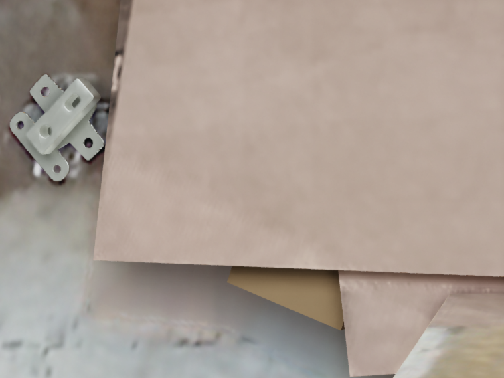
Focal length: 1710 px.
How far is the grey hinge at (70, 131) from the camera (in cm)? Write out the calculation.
Real size ≈ 5.8 cm
Edge pixels: (33, 86), (92, 157)
Apparent size = √((92 − 33)² + (157 − 86)²) = 92 px
Depth = focal length × real size ÷ apparent size = 1710 × 5.8 ÷ 92 = 107.8 cm
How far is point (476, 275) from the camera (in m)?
0.859
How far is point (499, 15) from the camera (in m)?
0.857
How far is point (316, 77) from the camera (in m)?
0.903
